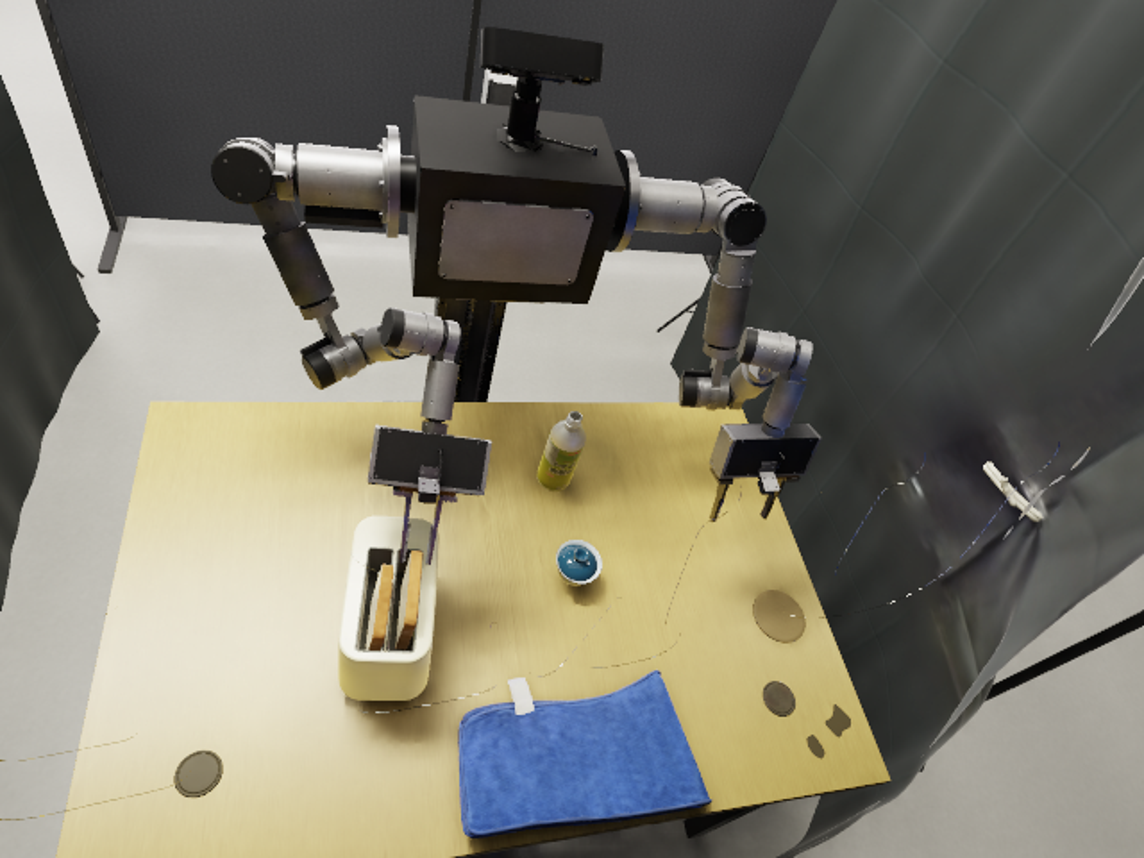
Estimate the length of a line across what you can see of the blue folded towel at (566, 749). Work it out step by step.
Real span ≈ 34.5 cm
Edges: (459, 762), (684, 736)
Span in the image = √((684 - 459)² + (762 - 736)²) = 226 px
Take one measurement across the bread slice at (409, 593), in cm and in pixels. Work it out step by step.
Real span ≈ 14.1 cm
Edges: (404, 648), (414, 550)
Span in the image = √((414 - 404)² + (648 - 550)²) = 99 px
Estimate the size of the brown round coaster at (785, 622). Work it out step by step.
Real span ≈ 10.3 cm
Edges: (758, 595), (800, 637)
Span in the image = √((800 - 758)² + (637 - 595)²) = 59 px
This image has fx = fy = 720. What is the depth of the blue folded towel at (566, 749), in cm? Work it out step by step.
Depth = focal length × real span / span in the image = 720 × 34.5 / 226 = 109.9 cm
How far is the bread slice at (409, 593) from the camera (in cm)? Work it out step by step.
Depth = focal length × real span / span in the image = 720 × 14.1 / 99 = 102.5 cm
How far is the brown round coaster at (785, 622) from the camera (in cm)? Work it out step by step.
Depth = focal length × real span / span in the image = 720 × 10.3 / 59 = 125.7 cm
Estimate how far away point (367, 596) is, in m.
1.08
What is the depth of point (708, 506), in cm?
144.6
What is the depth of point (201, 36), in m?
2.08
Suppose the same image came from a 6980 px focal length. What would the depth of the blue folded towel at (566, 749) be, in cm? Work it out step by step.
Depth = focal length × real span / span in the image = 6980 × 34.5 / 226 = 1065.5 cm
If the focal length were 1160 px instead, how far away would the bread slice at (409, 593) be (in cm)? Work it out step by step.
Depth = focal length × real span / span in the image = 1160 × 14.1 / 99 = 165.2 cm
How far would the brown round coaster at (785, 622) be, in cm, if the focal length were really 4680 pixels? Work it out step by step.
Depth = focal length × real span / span in the image = 4680 × 10.3 / 59 = 817.0 cm
